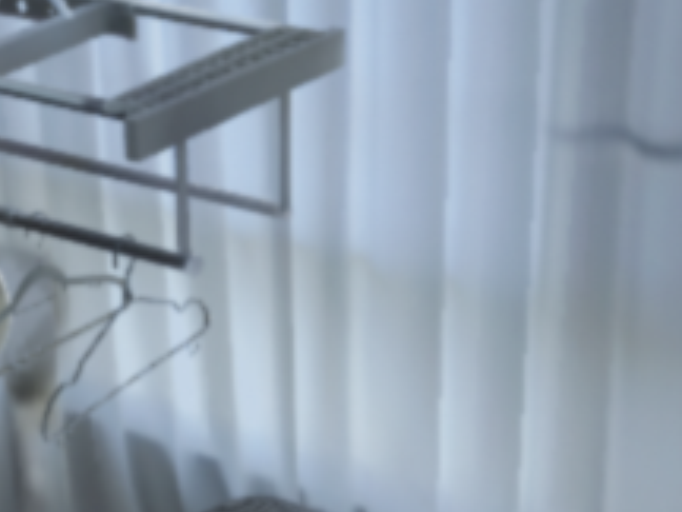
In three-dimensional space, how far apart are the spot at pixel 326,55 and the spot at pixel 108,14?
approximately 39 cm

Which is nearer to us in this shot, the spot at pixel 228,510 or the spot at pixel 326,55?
the spot at pixel 326,55

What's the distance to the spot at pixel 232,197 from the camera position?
approximately 258 cm

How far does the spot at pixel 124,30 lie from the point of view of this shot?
approximately 271 cm

